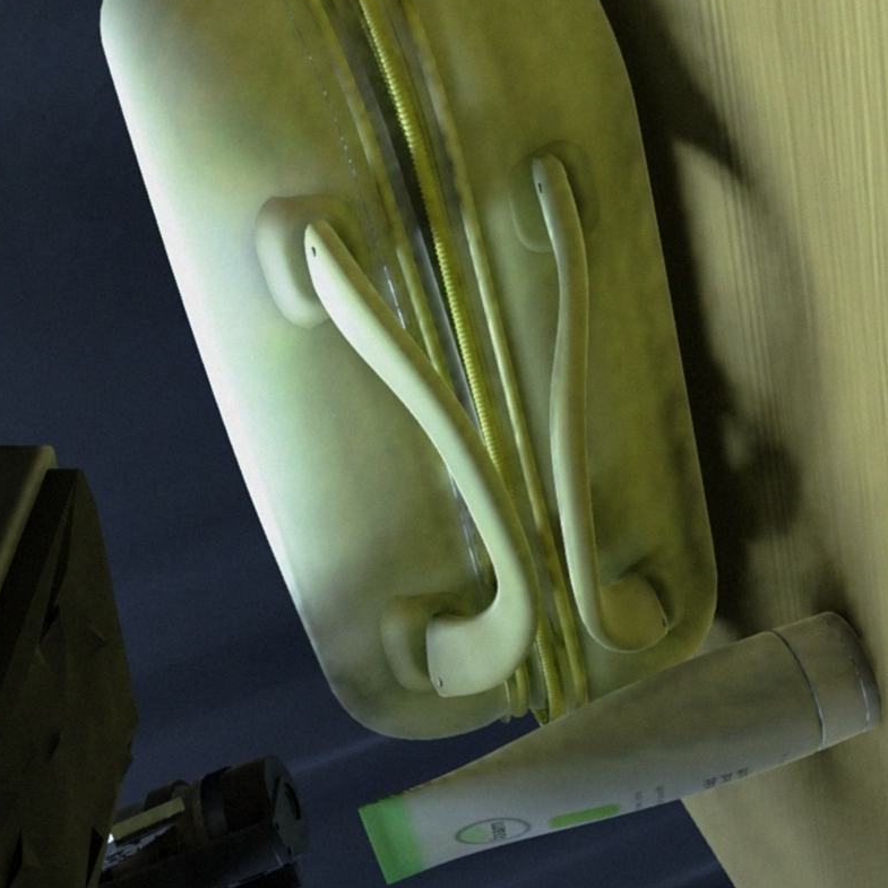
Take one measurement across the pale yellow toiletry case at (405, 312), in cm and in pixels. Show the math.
True size: about 14.7 cm
Edge pixels: (208, 374), (659, 233)
Size in the image = sqrt((659 - 208)^2 + (374 - 233)^2) = 473 px
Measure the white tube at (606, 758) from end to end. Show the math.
True size: about 13.2 cm
Edge pixels: (372, 844), (808, 685)
Size in the image = sqrt((808 - 372)^2 + (844 - 685)^2) = 464 px
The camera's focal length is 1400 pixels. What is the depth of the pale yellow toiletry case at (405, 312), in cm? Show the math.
Depth = focal length * true size / size in the image = 1400 * 14.7 / 473 = 43.5 cm
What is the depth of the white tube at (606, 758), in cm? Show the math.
Depth = focal length * true size / size in the image = 1400 * 13.2 / 464 = 39.8 cm
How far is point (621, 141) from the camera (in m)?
0.417
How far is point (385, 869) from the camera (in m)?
0.411
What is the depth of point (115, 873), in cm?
83.9
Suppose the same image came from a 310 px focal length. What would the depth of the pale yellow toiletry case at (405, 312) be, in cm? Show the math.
Depth = focal length * true size / size in the image = 310 * 14.7 / 473 = 9.6 cm
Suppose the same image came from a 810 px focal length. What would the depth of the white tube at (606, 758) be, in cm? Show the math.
Depth = focal length * true size / size in the image = 810 * 13.2 / 464 = 23.0 cm
